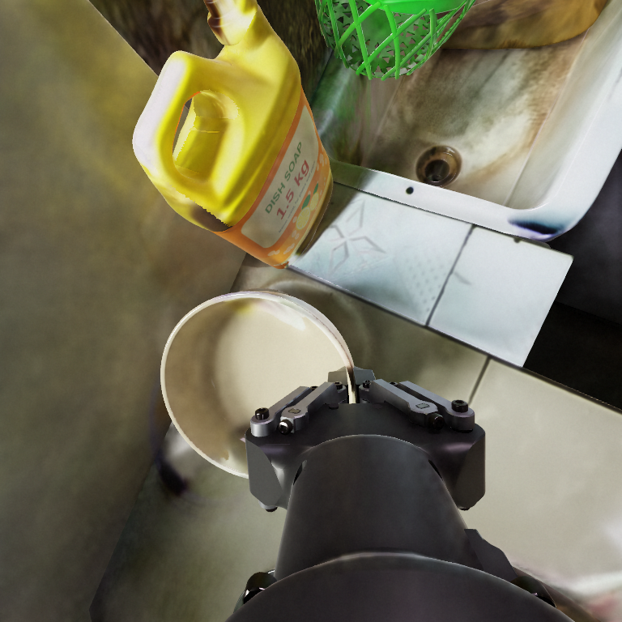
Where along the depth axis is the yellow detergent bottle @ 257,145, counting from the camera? About 8.6 inches
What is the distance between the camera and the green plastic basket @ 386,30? About 11.1 inches
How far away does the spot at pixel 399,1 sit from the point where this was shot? About 7.7 inches
